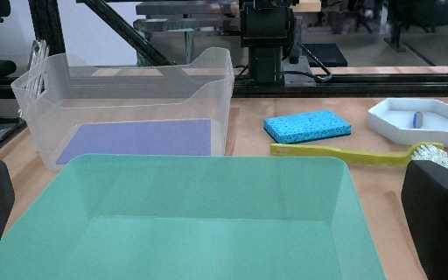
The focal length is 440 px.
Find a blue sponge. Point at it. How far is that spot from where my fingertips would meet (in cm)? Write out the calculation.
Where the fingertips would meet: pixel (205, 186), depth ≈ 9.4 cm
Blue sponge: pixel (298, 130), depth ≈ 57.4 cm
Ahead = object depth − fingertip depth = 57.4 − 9.4 = 48.0 cm
Right of the fingertips ≈ 10.2 cm
Down from the fingertips ≈ -2.2 cm
Total distance = √(ahead² + right² + down²) = √(48.0² + 10.2² + (-2.2)²) = 49.1 cm
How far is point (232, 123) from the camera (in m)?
0.642
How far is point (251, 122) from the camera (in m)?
0.646
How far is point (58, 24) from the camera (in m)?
0.731
